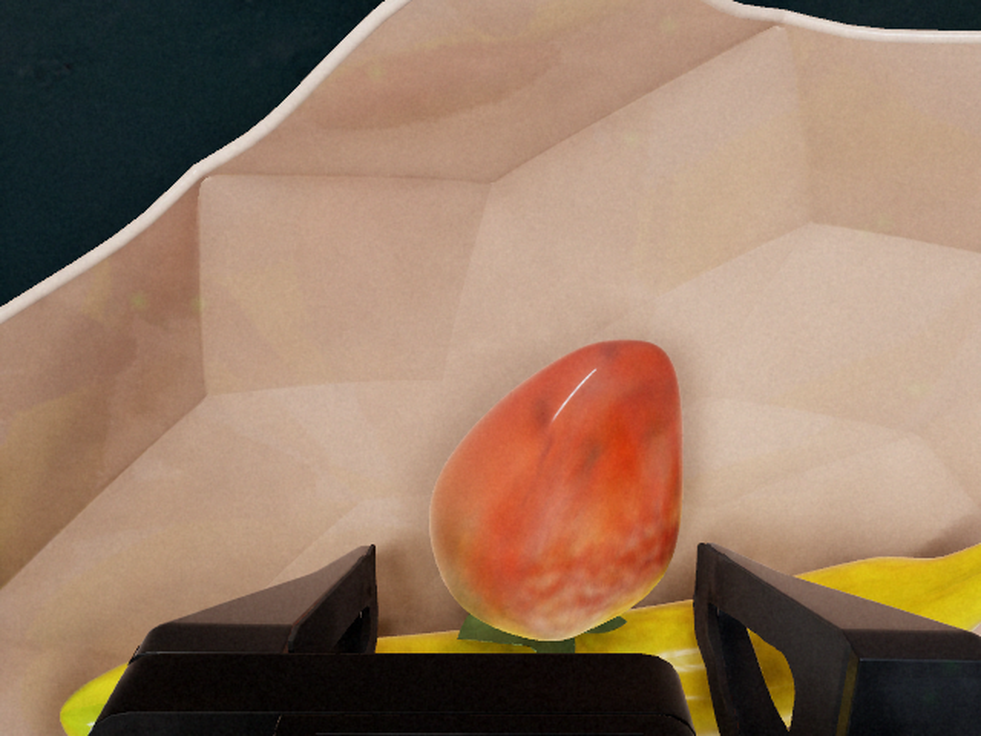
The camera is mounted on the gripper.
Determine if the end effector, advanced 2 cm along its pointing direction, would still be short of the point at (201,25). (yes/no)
no
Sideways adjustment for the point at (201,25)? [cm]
6.1 cm to the left
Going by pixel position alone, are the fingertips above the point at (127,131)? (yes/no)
no
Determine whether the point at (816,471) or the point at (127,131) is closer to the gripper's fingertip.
the point at (816,471)
